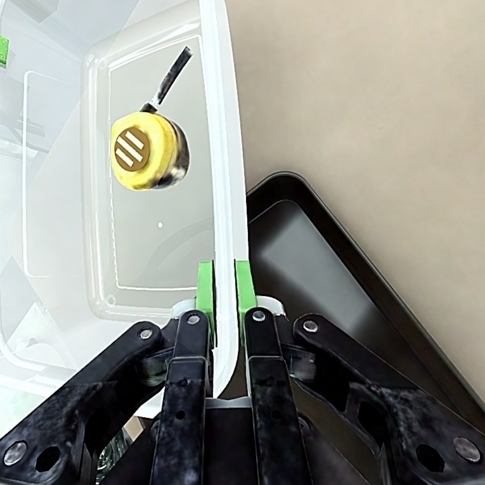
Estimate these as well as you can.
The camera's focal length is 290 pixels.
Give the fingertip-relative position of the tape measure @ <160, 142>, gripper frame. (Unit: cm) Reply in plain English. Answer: It's 5 cm left, 5 cm up and 10 cm forward.
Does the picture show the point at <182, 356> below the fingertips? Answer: Yes.
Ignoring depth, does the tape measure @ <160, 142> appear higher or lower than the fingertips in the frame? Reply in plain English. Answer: The tape measure @ <160, 142> is higher in the frame.
